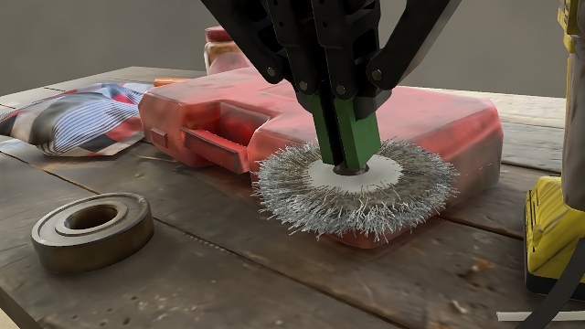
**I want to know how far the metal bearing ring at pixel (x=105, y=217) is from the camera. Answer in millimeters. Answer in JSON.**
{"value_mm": 486}

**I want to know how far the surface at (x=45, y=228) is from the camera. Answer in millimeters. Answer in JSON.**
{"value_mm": 449}

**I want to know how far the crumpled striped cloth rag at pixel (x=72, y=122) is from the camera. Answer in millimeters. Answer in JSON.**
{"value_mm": 770}

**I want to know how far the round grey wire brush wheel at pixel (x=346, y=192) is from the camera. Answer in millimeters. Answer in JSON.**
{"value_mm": 209}

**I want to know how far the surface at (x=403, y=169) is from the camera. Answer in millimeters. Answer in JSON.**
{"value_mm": 231}

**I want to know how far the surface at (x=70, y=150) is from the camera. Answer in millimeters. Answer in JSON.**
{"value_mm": 730}

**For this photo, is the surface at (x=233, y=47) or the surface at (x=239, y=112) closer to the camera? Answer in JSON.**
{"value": "surface at (x=239, y=112)"}

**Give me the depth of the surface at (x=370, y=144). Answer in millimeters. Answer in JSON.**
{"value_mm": 225}

